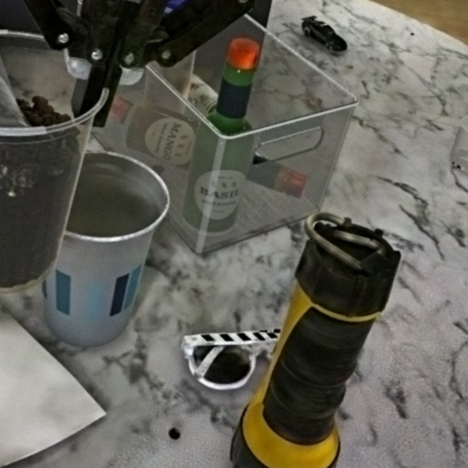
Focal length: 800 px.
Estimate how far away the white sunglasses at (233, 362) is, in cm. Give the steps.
Actual span ≈ 3.9 cm
Endpoints: (231, 332), (236, 388)
Span in the image = √((236 − 231)² + (388 − 332)²) = 56 px
Distance from the camera = focal length × actual span ÷ span in the image = 800 × 3.9 ÷ 56 = 55.7 cm
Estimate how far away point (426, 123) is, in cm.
93.5
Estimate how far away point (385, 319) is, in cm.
66.0
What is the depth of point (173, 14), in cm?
41.5
